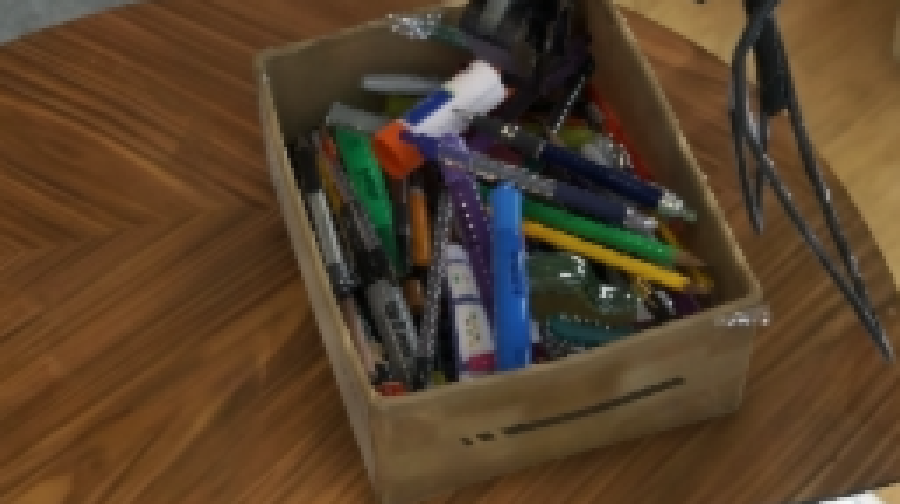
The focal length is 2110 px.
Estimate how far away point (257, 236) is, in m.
1.186
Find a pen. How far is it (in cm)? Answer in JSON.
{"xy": [467, 155], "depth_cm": 109.1}
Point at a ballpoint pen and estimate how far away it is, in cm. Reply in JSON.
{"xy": [635, 183], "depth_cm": 108.6}
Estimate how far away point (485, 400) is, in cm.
100.4
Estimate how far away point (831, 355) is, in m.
1.116
